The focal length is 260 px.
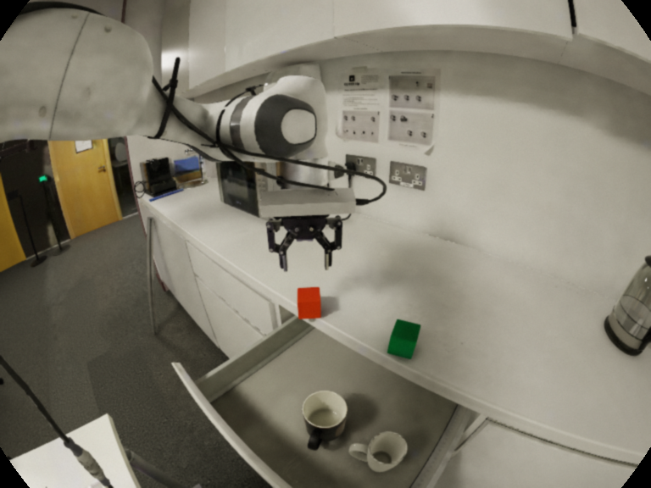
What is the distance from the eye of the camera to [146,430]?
91.9 centimetres

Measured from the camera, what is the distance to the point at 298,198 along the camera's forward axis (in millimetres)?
361

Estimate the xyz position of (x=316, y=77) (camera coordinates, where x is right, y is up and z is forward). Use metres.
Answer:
(-0.037, 0.692, 0.949)

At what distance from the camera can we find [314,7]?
21.88 inches

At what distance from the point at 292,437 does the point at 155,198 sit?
1.574m

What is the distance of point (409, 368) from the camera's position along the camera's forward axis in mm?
428

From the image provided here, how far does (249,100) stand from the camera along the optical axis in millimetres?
290

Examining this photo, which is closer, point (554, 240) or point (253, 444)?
point (253, 444)

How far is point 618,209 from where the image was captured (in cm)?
42.7

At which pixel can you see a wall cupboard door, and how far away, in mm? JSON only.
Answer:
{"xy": [208, 49], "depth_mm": 949}

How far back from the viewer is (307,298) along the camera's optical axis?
540 millimetres

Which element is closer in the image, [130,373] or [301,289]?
[301,289]

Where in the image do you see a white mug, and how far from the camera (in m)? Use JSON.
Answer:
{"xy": [383, 447], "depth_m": 0.421}

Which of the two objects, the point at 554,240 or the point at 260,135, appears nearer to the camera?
the point at 260,135

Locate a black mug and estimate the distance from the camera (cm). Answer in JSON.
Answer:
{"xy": [316, 415], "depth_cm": 51.4}

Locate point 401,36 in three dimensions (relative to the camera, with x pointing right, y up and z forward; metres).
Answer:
(0.216, 0.589, 0.569)

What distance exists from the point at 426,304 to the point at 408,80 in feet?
2.363

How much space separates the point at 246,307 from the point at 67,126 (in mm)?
768

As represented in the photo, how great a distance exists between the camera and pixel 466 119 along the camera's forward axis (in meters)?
0.684

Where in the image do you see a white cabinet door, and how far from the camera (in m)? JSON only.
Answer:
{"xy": [179, 252], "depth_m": 1.183}

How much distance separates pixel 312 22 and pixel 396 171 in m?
0.592

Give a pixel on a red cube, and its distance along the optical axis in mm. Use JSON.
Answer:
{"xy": [312, 298], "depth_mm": 540}
